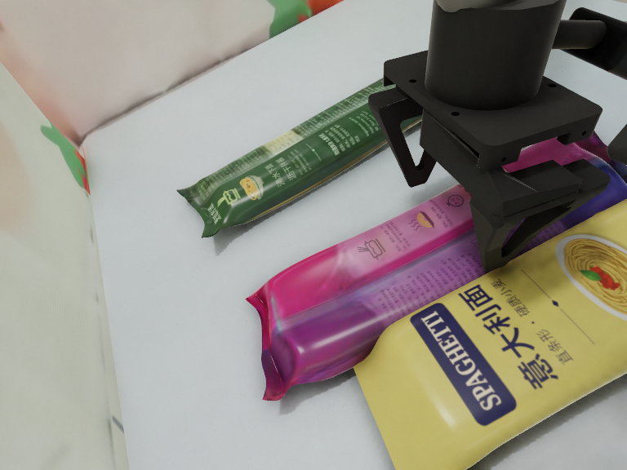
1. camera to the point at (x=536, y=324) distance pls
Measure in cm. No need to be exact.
23
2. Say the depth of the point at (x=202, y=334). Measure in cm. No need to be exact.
33
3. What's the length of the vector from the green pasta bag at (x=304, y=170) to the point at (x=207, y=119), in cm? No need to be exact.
22
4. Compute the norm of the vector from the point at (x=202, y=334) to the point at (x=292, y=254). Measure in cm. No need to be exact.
10
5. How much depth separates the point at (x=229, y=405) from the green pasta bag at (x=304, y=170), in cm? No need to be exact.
10
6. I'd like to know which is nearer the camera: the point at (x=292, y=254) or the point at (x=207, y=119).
point at (x=292, y=254)
